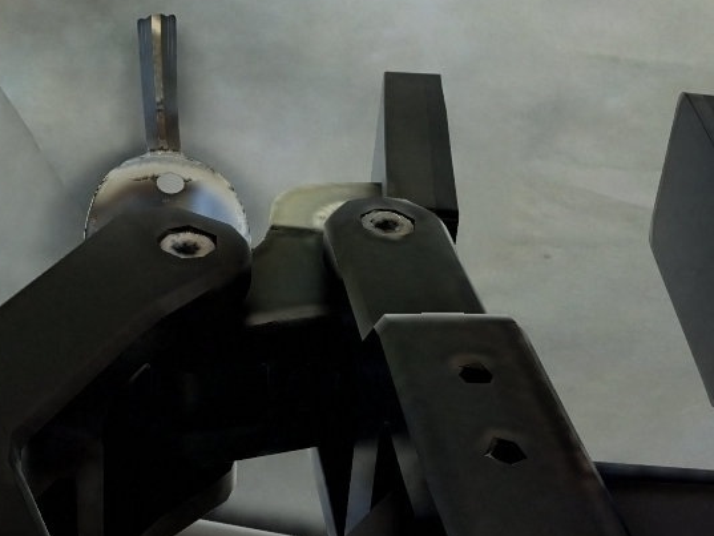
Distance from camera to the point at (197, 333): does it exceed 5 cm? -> yep
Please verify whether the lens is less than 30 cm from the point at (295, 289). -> yep
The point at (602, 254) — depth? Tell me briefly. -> The range from the camera to the point at (602, 254) is 30.3 cm.
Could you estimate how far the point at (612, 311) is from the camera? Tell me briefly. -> The camera sees the point at (612, 311) at a depth of 31.7 cm.
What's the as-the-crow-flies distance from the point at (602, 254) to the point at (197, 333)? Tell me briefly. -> The point at (197, 333) lies at a distance from the point at (602, 254) of about 19.6 cm.
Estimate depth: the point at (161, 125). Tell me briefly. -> The z-distance from the camera to the point at (161, 125) is 25.7 cm.
